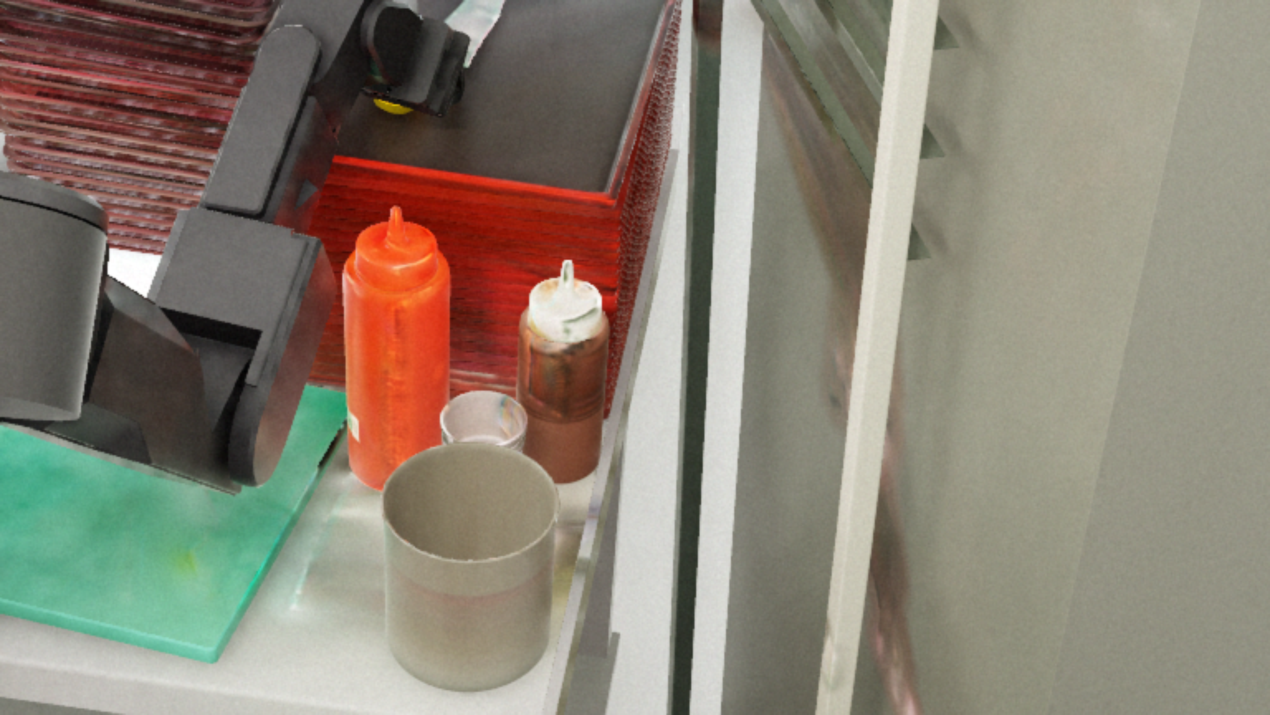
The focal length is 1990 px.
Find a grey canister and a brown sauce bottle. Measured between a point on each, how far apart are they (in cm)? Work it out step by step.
Grey canister: at (442, 535), depth: about 145.5 cm
Brown sauce bottle: at (553, 389), depth: about 150.8 cm
Difference in the image plane: about 13.1 cm
Depth difference = 150.8 - 145.5 = 5.3 cm
Total distance = sqrt(difference in the image plane^2 + depth difference^2) = sqrt(13.1^2 + 5.3^2) = 14.1 cm
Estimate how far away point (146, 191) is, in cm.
167.1
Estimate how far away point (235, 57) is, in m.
1.589
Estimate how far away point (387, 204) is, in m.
1.517
